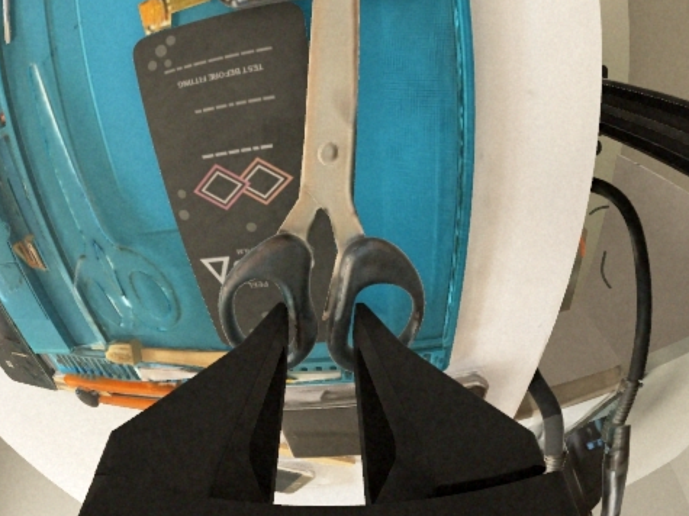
Can you tell which is nearer the fingertips, the orange flex cable or the black grey hose @ (544,399)? orange flex cable
Can you tell which is nearer the fingertips, the orange utility knife or the wooden brush @ (119,352)? wooden brush
Camera distance of the blue silicone mat @ (76,277) (cm)? Digits only. 17.4
how far is the blue silicone mat @ (76,277) off the gripper centerline, left or right (cm)? Digits only. Count right as positive. -14.5
